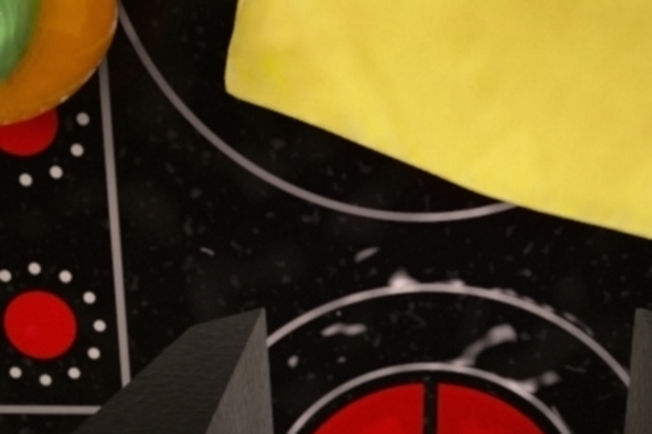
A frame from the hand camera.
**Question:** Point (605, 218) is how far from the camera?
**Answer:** Depth: 160 mm.

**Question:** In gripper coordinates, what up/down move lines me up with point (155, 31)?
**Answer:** The TCP, moving up or down in the gripper's own frame to center on point (155, 31), needs to go 34 mm up.

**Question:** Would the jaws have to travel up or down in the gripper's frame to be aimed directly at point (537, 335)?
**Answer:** For pointing at point (537, 335), the required vertical shift in the gripper's own frame is down.

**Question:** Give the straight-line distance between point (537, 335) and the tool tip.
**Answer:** 68 mm in a straight line.

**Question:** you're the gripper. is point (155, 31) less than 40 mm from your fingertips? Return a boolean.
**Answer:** false

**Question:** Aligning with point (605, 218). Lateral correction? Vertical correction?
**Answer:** 28 mm right and 4 mm up in the end effector's frame.

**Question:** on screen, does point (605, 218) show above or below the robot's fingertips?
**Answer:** Point (605, 218) appears above the robot's fingertips in the picture.

